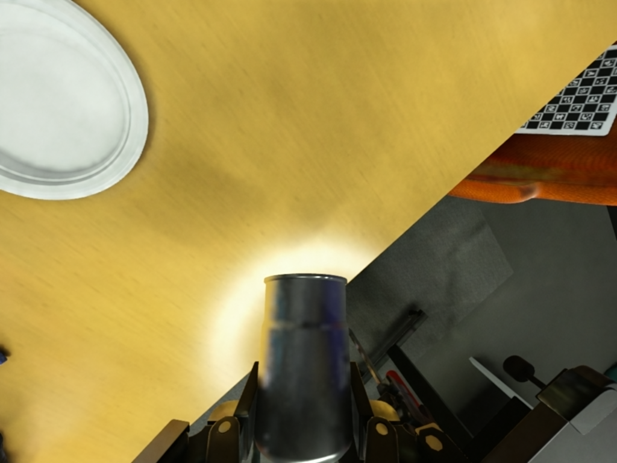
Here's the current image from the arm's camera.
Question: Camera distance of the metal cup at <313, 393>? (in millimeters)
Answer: Maybe 91 millimeters.

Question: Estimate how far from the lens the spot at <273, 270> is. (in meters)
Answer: About 0.256 meters from the camera.

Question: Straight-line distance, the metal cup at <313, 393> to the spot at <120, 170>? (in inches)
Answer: approx 9.8 inches

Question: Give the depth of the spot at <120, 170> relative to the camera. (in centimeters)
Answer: Looks like 18.9 centimeters.

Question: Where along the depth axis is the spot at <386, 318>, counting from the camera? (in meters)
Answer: Its depth is about 1.242 meters.

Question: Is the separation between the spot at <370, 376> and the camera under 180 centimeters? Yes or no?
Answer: yes

